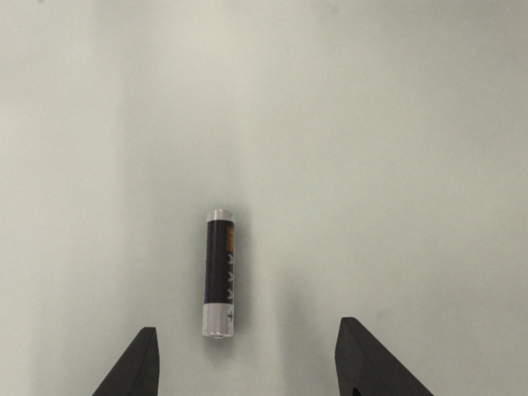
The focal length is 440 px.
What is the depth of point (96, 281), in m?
0.159
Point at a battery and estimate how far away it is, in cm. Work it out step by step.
Pixel: (221, 247)
Endpoints: (217, 338), (221, 209)
Size in the image = sqrt((221 - 217)^2 + (338 - 209)^2) = 129 px
True size ≈ 4.4 cm
Distance from the camera = focal length * true size / size in the image = 440 * 4.4 / 129 = 15.0 cm
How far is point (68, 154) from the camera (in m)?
0.178
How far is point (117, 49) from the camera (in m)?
0.197
